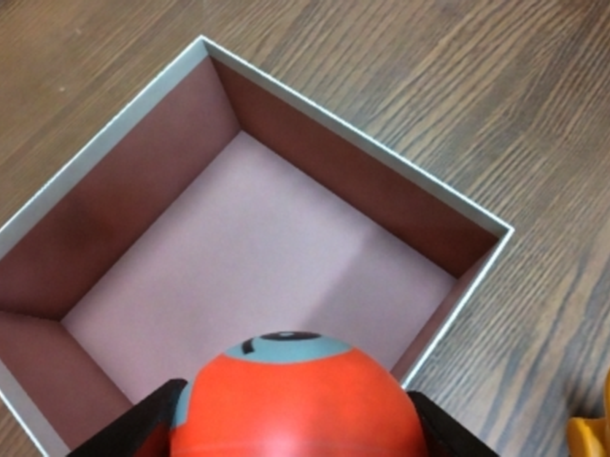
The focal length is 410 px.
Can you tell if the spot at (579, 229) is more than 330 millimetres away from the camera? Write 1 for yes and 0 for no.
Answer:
0
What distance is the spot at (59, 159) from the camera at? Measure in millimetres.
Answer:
Around 322 millimetres.
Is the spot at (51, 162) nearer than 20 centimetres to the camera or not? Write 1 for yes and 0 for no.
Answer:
0
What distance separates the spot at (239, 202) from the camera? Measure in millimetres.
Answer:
The camera is 288 millimetres from the spot at (239, 202).
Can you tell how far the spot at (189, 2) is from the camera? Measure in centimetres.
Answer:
36.5 centimetres, roughly.
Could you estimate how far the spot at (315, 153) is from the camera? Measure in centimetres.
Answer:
24.8 centimetres.
